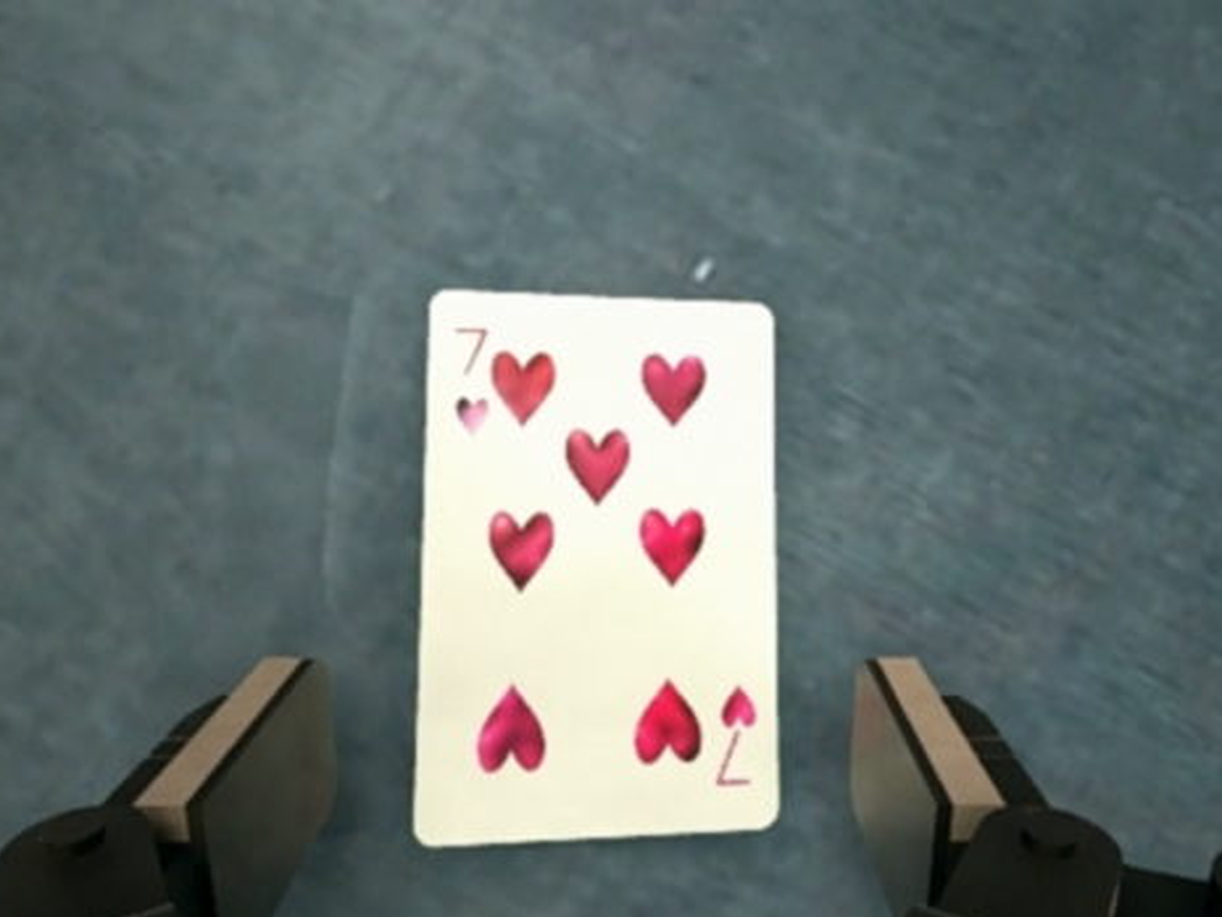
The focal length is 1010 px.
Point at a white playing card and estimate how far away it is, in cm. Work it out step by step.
Location: (591, 504)
Edge pixels: (596, 298), (596, 837)
Span in pixels = 837 − 298 = 539 px
True span ≈ 8.7 cm
Distance from the camera = focal length × true span / span in pixels = 1010 × 8.7 / 539 = 16.3 cm
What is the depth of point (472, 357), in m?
0.169
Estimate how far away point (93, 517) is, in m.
0.164
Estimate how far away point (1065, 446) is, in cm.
16.8
